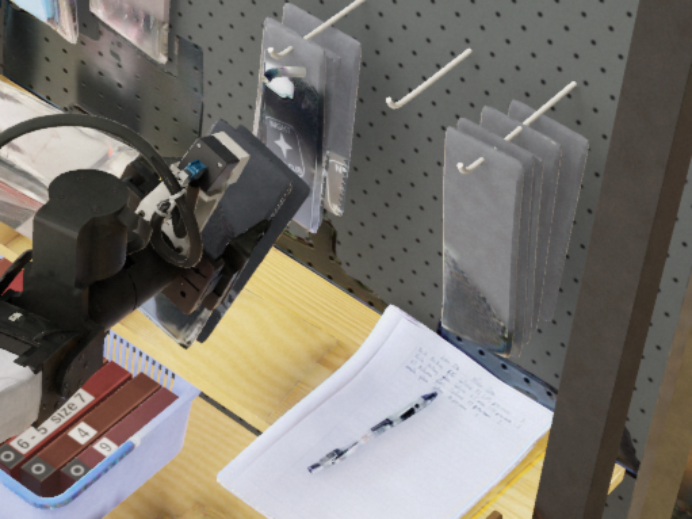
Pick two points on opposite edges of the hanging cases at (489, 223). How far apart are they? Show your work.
Physical size ≈ 10.7 cm
Edge pixels: (442, 214), (568, 240)
Size in pixels = sqrt((568 - 442)^2 + (240 - 214)^2) = 129 px
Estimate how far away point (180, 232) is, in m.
1.419
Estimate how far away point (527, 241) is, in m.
1.483
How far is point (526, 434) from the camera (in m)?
1.713
